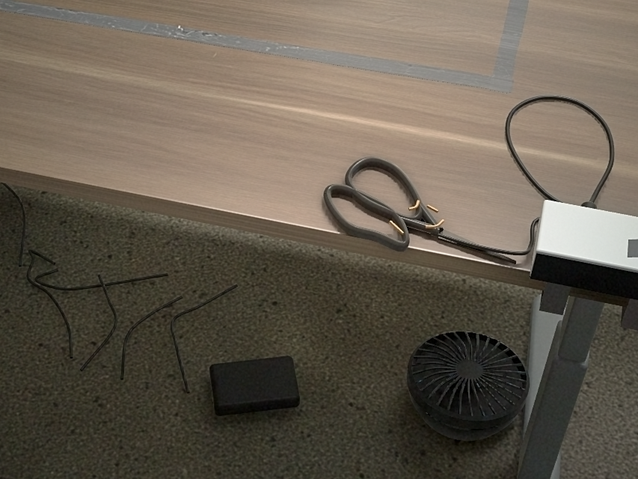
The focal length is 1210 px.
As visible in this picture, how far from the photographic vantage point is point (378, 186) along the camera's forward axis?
127.4 cm

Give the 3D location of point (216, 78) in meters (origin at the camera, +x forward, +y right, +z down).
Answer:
(1.380, -0.117, -0.184)

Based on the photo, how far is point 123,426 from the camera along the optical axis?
2069 millimetres

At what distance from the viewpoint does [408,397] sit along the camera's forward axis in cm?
212.8

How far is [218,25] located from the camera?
4.733ft

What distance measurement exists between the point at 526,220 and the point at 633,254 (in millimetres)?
125

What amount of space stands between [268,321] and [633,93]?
100.8 centimetres

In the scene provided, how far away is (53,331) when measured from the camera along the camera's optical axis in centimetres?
219.7

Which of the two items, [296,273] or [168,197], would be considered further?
[296,273]

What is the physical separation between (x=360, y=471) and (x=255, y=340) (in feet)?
1.066

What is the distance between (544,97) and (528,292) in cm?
97.3

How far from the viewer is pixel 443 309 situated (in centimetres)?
226.2

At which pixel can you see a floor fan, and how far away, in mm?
[463,390], 2066 mm

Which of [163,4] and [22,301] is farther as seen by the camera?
[22,301]

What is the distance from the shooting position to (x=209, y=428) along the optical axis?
2072 millimetres

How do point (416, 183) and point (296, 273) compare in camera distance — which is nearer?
point (416, 183)

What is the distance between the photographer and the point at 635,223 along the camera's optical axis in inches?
47.00

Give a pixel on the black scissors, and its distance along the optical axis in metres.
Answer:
(379, 206), 1.239 metres

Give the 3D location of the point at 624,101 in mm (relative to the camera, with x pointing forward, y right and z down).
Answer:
(1375, 345, -156)

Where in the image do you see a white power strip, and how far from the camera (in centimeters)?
(609, 244), 117.4 centimeters
